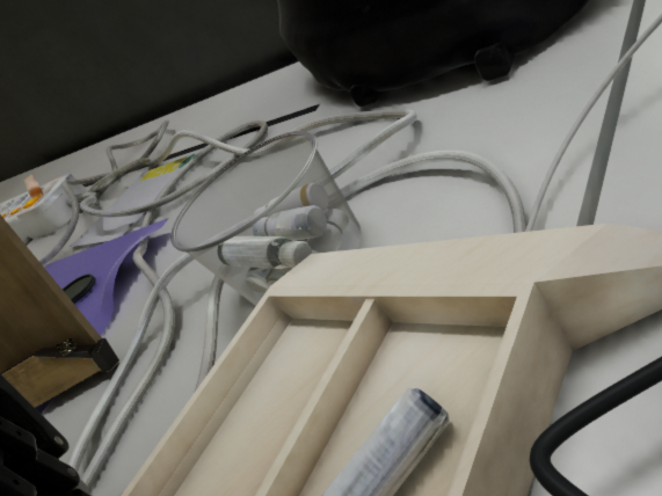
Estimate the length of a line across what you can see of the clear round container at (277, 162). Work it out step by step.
Real size ≈ 10.2 cm
Edge pixels: (194, 259), (334, 181)
Size in pixels = sqrt((334 - 194)^2 + (259 - 181)^2) = 160 px
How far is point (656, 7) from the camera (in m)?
0.452
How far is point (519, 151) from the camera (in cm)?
41.0
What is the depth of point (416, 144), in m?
0.492
